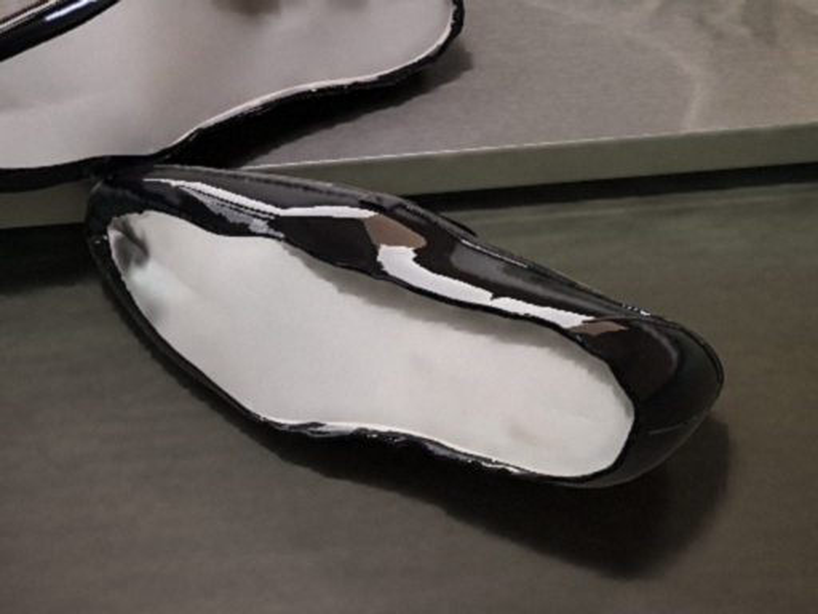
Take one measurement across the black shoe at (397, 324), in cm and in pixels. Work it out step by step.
Real span ≈ 9.5 cm
Endpoints: (375, 440), (421, 208)
Span in the image = √((421 − 375)² + (440 − 208)²) = 237 px
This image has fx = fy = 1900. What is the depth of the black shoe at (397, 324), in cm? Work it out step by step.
Depth = focal length × real span / span in the image = 1900 × 9.5 / 237 = 76.2 cm
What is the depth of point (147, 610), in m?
0.701
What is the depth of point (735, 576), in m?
0.705
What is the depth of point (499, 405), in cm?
69.3
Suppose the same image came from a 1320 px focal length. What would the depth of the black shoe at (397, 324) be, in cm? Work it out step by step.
Depth = focal length × real span / span in the image = 1320 × 9.5 / 237 = 52.9 cm
